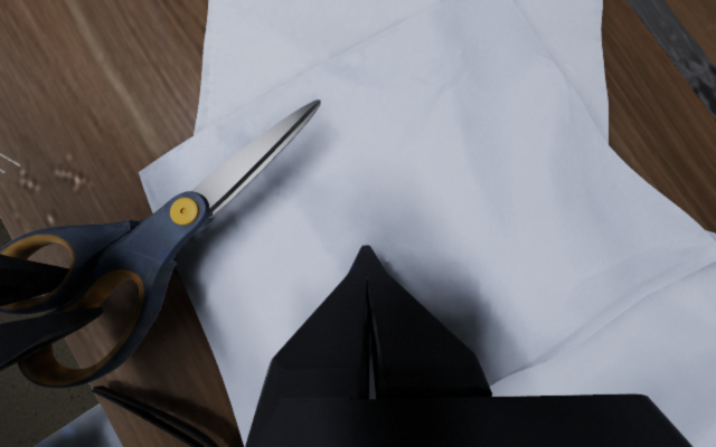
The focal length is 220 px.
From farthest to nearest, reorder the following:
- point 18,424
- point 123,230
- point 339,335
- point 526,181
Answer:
point 18,424 → point 526,181 → point 123,230 → point 339,335

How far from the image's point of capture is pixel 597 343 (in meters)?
0.129

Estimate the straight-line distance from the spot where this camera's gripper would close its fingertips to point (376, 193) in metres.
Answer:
0.046

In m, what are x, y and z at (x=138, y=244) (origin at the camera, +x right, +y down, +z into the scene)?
(-0.109, 0.010, 0.109)

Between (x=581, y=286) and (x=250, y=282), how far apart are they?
7.56 inches

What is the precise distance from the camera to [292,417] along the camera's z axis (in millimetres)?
37

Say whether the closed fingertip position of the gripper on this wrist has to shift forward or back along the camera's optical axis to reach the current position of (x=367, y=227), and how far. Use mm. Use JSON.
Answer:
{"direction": "forward", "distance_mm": 23}

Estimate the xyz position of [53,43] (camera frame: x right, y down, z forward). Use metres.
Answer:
(-0.215, -0.127, 0.154)

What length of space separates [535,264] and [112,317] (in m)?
0.268

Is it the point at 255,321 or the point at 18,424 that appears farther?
the point at 18,424

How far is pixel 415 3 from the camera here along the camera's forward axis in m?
0.152

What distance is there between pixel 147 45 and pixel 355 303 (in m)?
0.229

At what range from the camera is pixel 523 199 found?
13.6cm

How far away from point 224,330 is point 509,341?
16.0cm

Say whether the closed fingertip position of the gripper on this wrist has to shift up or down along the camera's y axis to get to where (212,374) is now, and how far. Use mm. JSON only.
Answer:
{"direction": "down", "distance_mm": 82}

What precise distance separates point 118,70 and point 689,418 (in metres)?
0.428

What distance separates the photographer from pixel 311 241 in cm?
13.9

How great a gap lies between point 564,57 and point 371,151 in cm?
15.1

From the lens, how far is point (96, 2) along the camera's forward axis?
15.6 centimetres

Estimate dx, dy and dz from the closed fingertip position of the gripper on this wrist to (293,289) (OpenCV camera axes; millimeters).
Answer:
(-44, 24, 15)

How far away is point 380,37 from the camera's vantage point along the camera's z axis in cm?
14.8

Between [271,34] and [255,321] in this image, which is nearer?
[255,321]

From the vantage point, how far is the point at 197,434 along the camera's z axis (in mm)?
126

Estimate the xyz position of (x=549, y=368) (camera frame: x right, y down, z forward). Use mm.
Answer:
(115, 87, 131)

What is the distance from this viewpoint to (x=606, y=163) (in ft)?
0.450

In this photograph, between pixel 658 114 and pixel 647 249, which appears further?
pixel 658 114

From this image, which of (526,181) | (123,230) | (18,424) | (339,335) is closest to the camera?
(339,335)
